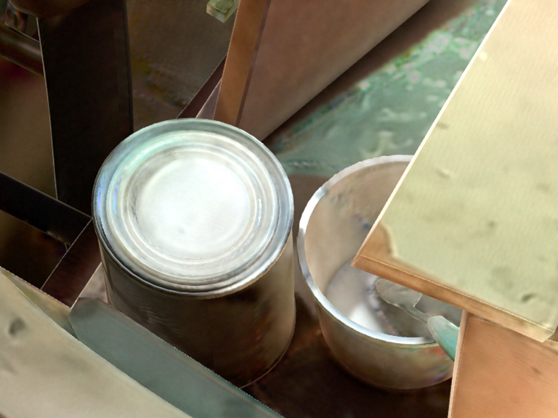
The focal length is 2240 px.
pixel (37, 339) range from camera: 88.0 centimetres.
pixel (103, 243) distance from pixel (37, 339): 23.6 centimetres.
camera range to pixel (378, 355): 116.6 centimetres.
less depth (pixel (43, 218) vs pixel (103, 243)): Pixel (103, 243).
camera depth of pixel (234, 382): 120.2 centimetres.
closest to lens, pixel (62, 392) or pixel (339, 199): Pixel (62, 392).
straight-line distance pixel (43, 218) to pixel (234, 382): 21.5 centimetres.
